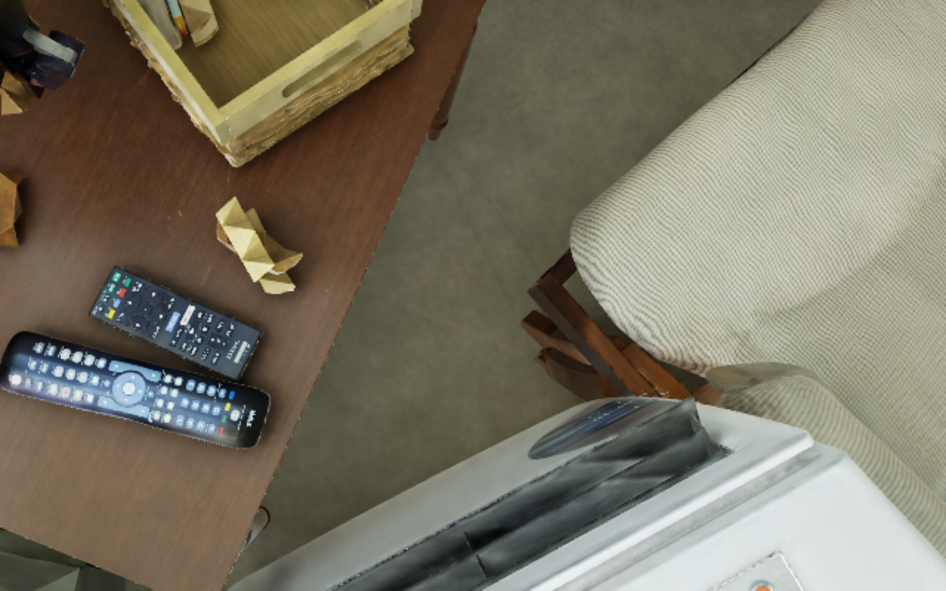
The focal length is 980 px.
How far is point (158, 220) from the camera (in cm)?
81.5
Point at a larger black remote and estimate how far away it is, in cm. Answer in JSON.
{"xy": [129, 381], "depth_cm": 76.1}
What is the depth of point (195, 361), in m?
0.779
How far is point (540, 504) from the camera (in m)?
0.658
